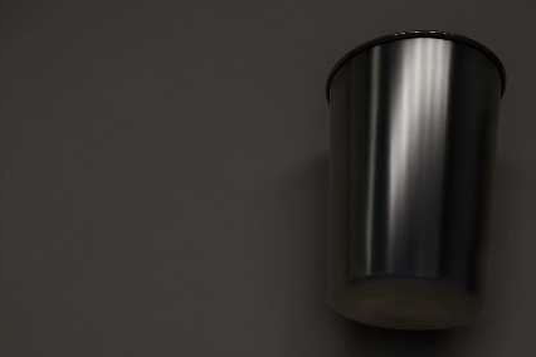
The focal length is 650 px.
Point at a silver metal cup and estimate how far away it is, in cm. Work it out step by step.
Position in the image: (437, 169)
Endpoints: (416, 30), (416, 329)
Size in pixels = 329 - 30 = 299 px
Real size ≈ 9.5 cm
Distance from the camera = focal length × real size / size in pixels = 650 × 9.5 / 299 = 20.7 cm
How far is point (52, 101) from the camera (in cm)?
30.3
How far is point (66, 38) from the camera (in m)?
0.32
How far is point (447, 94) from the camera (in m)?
0.20
